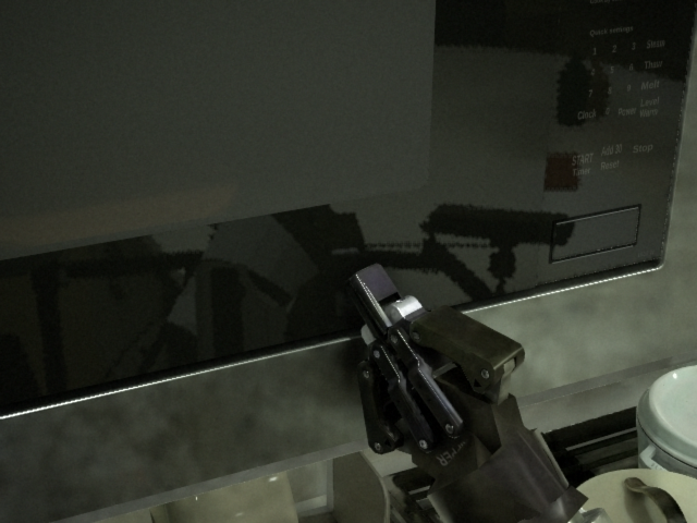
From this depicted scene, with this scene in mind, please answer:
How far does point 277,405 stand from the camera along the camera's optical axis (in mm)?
676

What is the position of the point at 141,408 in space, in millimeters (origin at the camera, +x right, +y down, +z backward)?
(-116, 82, -635)

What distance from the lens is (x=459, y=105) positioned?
2.134 ft

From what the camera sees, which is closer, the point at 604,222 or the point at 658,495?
the point at 604,222

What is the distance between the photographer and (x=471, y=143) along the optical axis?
66.5 centimetres

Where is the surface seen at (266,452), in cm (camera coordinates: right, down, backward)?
(-5.0, 11.5, -68.6)

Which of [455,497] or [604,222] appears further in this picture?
[604,222]

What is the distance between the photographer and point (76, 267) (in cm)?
58.6

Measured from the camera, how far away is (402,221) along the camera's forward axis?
665mm

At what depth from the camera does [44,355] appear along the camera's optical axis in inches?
23.53

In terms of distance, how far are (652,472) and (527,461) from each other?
29.09 inches

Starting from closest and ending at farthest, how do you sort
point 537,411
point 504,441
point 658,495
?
point 504,441 → point 658,495 → point 537,411

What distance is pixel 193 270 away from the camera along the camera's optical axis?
617 millimetres

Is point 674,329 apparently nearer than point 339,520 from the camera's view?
Yes

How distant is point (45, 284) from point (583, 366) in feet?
1.235

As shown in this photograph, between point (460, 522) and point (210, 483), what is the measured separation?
0.180 m

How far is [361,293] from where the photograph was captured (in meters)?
0.646

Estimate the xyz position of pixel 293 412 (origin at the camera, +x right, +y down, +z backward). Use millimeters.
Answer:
(-33, 91, -684)

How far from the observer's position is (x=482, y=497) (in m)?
0.602

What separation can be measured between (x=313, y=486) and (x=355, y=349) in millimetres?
849

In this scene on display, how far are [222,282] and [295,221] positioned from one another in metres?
0.053

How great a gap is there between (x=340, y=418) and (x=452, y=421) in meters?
0.105

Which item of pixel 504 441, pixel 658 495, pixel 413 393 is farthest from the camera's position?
pixel 658 495
